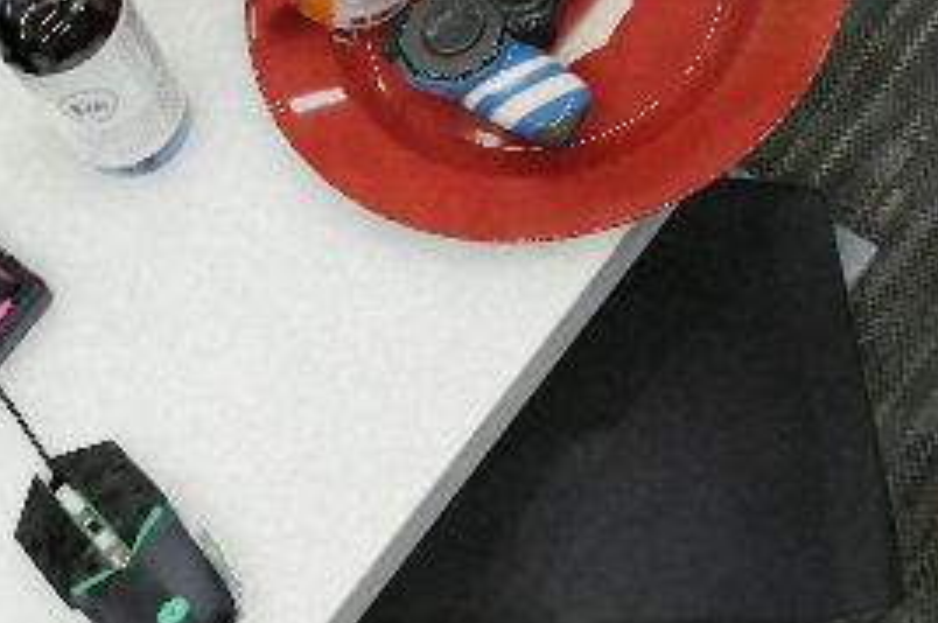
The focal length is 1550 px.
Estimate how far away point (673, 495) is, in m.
1.262
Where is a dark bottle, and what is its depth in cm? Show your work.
Position in the image: (145, 110)
Edge pixels: (38, 102), (146, 21)
Apparent size = √((146 − 38)² + (102 − 21)²) = 135 px
True size ≈ 5.6 cm
Depth = focal length × true size / apparent size = 1550 × 5.6 / 135 = 64.3 cm
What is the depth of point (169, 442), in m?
0.671
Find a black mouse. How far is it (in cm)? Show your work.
Position in the image: (155, 554)
Edge pixels: (81, 610), (180, 511)
Apparent size = √((180 − 81)² + (610 − 511)²) = 140 px
True size ≈ 5.6 cm
Depth = focal length × true size / apparent size = 1550 × 5.6 / 140 = 62.0 cm
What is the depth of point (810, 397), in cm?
124.8
